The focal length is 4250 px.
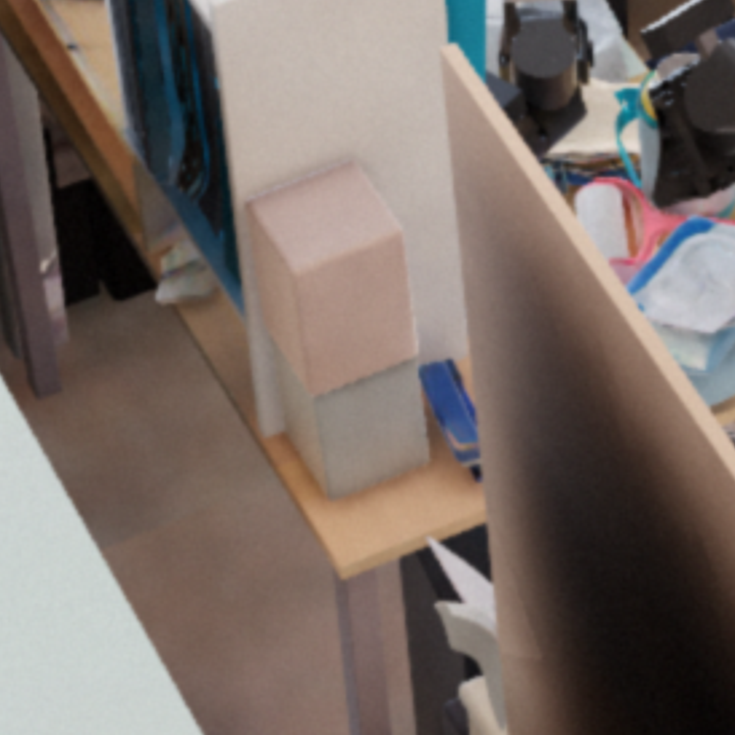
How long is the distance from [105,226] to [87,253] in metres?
0.063

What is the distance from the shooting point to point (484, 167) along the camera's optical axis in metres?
2.825

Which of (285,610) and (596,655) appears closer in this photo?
(596,655)

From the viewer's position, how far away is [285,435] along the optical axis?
143.70 inches

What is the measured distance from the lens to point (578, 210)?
3772 mm

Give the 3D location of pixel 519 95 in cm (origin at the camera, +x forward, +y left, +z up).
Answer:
(361.7, -12.9, 23.2)

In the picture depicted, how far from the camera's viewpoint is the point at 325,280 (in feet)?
11.151

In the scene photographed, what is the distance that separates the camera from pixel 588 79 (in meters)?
3.757

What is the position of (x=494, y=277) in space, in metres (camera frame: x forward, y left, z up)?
(2.904, -0.087, 0.061)

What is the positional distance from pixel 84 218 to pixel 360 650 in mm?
1119

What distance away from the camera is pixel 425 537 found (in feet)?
11.714

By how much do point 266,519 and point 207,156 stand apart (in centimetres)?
106.0

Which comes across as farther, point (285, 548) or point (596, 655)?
point (285, 548)

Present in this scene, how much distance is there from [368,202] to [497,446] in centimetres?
41.3

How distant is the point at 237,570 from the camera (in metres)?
4.504

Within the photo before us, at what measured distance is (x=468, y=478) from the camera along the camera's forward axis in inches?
141.91
